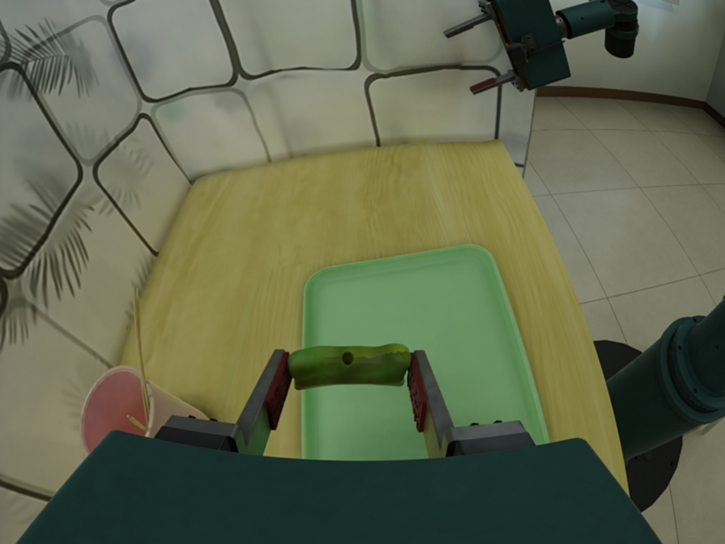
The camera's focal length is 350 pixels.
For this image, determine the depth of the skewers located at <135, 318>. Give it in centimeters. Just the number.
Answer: 18.7
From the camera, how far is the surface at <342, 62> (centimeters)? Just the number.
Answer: 44.7
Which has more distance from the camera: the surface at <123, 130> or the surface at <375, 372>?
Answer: surface at <123, 130>
